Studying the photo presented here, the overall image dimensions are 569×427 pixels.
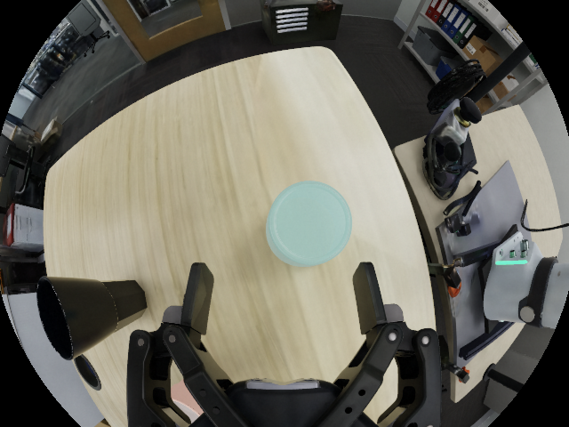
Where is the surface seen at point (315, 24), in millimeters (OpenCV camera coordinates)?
(258, -1587, 1168)

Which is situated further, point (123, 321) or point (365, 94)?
point (365, 94)

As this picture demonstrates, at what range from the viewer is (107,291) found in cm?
13.8

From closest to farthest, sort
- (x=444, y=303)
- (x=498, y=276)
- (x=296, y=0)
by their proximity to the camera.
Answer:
(x=498, y=276), (x=444, y=303), (x=296, y=0)

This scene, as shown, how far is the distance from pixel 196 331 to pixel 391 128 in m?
1.528

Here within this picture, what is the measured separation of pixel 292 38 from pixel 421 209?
1.808 meters

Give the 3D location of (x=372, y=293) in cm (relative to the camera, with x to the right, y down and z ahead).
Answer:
(4.4, 4.0, 8.9)

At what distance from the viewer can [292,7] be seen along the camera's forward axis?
971 mm

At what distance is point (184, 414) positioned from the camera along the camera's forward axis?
0.189 ft

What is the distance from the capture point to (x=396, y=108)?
1239 mm

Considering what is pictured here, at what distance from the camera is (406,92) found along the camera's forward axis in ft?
4.169

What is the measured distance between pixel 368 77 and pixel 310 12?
28.64 inches

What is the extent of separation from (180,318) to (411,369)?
127 millimetres

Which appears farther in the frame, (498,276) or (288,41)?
(288,41)

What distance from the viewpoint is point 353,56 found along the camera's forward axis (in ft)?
4.363

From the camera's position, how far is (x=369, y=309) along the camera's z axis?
3.48 inches

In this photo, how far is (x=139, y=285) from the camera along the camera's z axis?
20.1cm
